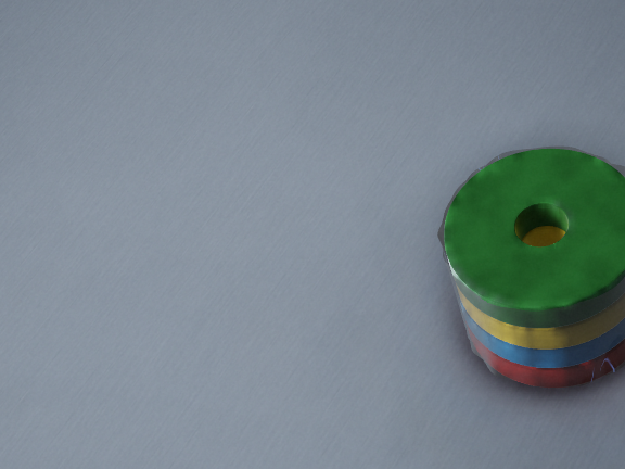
Prompt: If you stretched a string from the point at 608,438 straight to the point at 38,322, how long would it be? (in cm) Return JSON.
Response: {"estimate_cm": 14.7}

Prompt: Distance of the point at 624,198 from the lens? (in cm) Return JSON.
Response: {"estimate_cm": 28.4}

Prompt: I want to know how far the point at 37,237 is from the camera. (in cm) Return JSON.
Response: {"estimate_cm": 36.4}

Prompt: what is distance of the point at 38,322 to the camera
(in cm) Return JSON.
Response: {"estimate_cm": 34.6}

